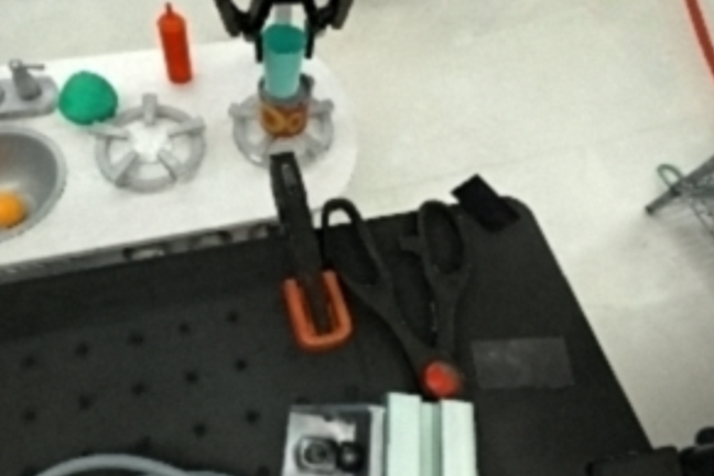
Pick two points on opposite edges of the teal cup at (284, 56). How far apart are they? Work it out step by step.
Real span: about 7.7 cm
Edges: (284, 25), (284, 98)
Apparent span = 98 - 25 = 73 px
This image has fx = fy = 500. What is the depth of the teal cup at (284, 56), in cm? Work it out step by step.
Depth = focal length * real span / apparent span = 500 * 7.7 / 73 = 52.7 cm
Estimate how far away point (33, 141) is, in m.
0.63
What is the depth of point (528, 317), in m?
0.29
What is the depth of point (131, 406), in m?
0.24
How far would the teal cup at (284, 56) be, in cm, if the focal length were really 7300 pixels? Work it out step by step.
Depth = focal length * real span / apparent span = 7300 * 7.7 / 73 = 770.0 cm
